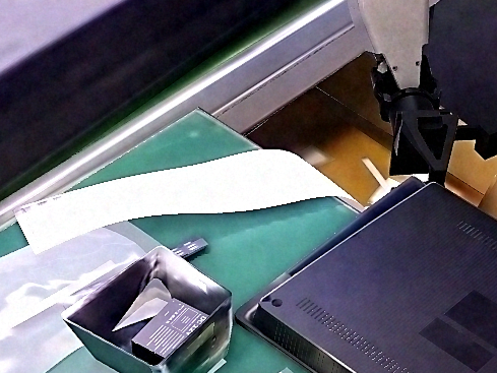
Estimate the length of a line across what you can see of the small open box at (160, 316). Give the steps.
True span ~ 13.5 cm
Edges: (109, 366), (206, 274)
Apparent span = sqrt((206 - 109)**2 + (366 - 274)**2) = 134 px
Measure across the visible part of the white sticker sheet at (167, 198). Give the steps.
True span ~ 35.8 cm
Edges: (16, 218), (328, 178)
Apparent span = sqrt((328 - 16)**2 + (218 - 178)**2) = 315 px
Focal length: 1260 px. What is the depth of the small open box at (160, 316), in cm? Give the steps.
Distance from the camera = focal length * true span / apparent span = 1260 * 13.5 / 134 = 126.9 cm
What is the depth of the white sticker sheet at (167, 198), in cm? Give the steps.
Distance from the camera = focal length * true span / apparent span = 1260 * 35.8 / 315 = 143.2 cm
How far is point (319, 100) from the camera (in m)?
2.22
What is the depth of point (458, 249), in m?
1.38
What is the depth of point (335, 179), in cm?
206.1
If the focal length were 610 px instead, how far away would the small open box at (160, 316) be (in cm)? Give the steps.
Distance from the camera = focal length * true span / apparent span = 610 * 13.5 / 134 = 61.5 cm
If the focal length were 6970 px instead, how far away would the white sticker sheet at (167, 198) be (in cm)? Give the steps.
Distance from the camera = focal length * true span / apparent span = 6970 * 35.8 / 315 = 792.1 cm
